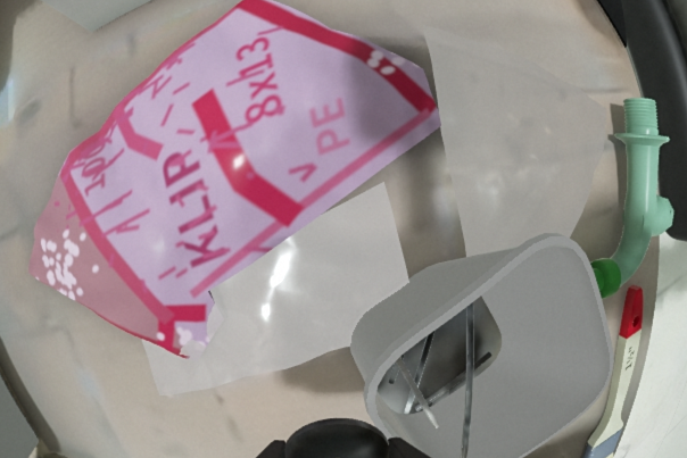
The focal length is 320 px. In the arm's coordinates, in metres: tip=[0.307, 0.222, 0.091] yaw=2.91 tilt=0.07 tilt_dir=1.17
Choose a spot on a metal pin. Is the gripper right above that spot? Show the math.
Metal pin: pixel (465, 441)
Going straight down, the gripper lands at: (329, 349)
Error right in the image ≈ 0.051 m
Error up in the image ≈ -0.026 m
Image right, in the arm's axes = (cos(yaw), sin(yaw)) = (cos(2.91), sin(2.91)) = (-0.973, 0.230)
Image up, in the arm's axes = (-sin(yaw), cos(yaw)) = (-0.230, -0.973)
Move = error right × image right + error up × image up = 0.051 × (-0.973, 0.230) + (-0.026) × (-0.230, -0.973) = (-0.044, 0.037) m
Target = tip + move = (0.307, 0.222) + (-0.044, 0.037) = (0.263, 0.259) m
Length of the move = √((-0.044)² + 0.037²) = 0.057 m
Lined up (within 0.02 m)? 0.057 ≥ 0.02, so no
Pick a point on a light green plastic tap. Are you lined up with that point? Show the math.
Light green plastic tap: pixel (647, 224)
Going straight down, the gripper lands at: (329, 349)
Error right in the image ≈ 0.164 m
Error up in the image ≈ 0.057 m
Image right, in the arm's axes = (cos(yaw), sin(yaw)) = (cos(2.91), sin(2.91)) = (-0.973, 0.230)
Image up, in the arm's axes = (-sin(yaw), cos(yaw)) = (-0.230, -0.973)
Move = error right × image right + error up × image up = 0.164 × (-0.973, 0.230) + 0.057 × (-0.230, -0.973) = (-0.173, -0.018) m
Target = tip + move = (0.307, 0.222) + (-0.173, -0.018) = (0.134, 0.204) m
Length of the move = √((-0.173)² + (-0.018)²) = 0.174 m
Lined up (within 0.02 m)? 0.174 ≥ 0.02, so no
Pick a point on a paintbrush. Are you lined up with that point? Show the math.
Paintbrush: pixel (603, 435)
Going straight down, the gripper lands at: (329, 349)
Error right in the image ≈ 0.203 m
Error up in the image ≈ -0.098 m
Image right, in the arm's axes = (cos(yaw), sin(yaw)) = (cos(2.91), sin(2.91)) = (-0.973, 0.230)
Image up, in the arm's axes = (-sin(yaw), cos(yaw)) = (-0.230, -0.973)
Move = error right × image right + error up × image up = 0.203 × (-0.973, 0.230) + (-0.098) × (-0.230, -0.973) = (-0.175, 0.142) m
Target = tip + move = (0.307, 0.222) + (-0.175, 0.142) = (0.132, 0.364) m
Length of the move = √((-0.175)² + 0.142²) = 0.225 m
Lined up (within 0.02 m)? 0.225 ≥ 0.02, so no
